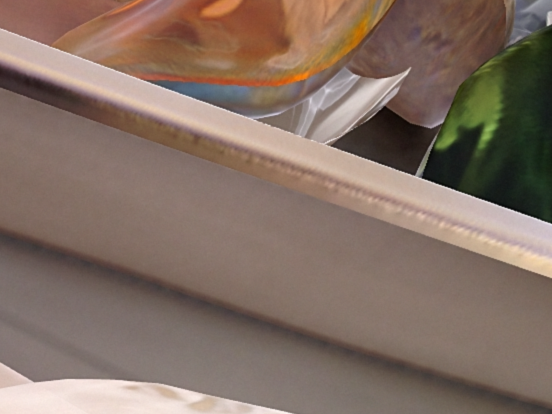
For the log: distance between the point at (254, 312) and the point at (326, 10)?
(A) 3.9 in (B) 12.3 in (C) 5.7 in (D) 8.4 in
C
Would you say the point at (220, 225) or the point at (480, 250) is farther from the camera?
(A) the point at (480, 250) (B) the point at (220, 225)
B
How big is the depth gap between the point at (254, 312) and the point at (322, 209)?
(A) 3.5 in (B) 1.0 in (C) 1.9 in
A
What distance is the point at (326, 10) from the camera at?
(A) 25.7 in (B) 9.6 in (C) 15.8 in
C
